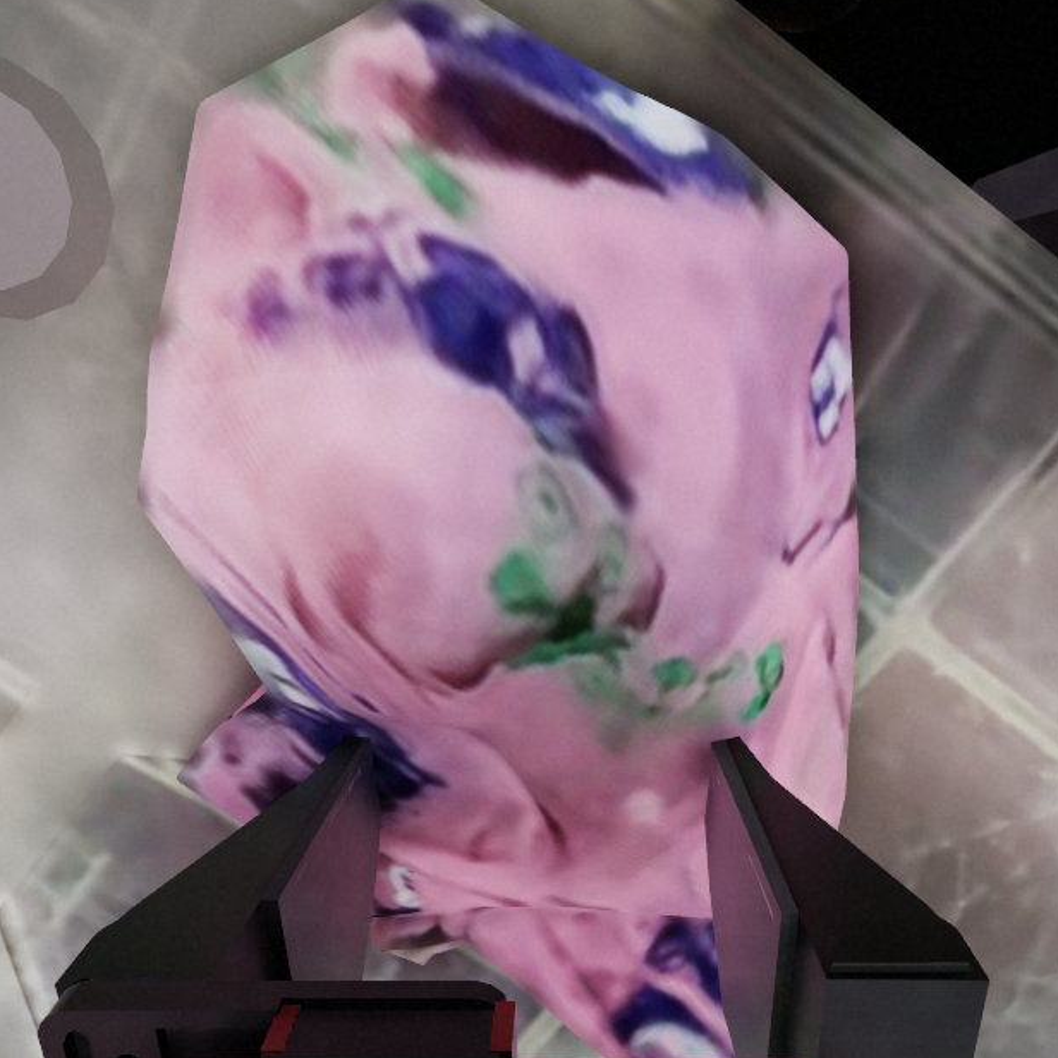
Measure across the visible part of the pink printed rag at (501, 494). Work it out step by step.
True size ≈ 20.4 cm
Edge pixels: (470, 942), (534, 36)
Size in pixels = √((534 − 470)² + (942 − 36)²) = 908 px
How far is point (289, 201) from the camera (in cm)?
14.3
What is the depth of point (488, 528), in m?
0.145
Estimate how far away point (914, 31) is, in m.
0.426
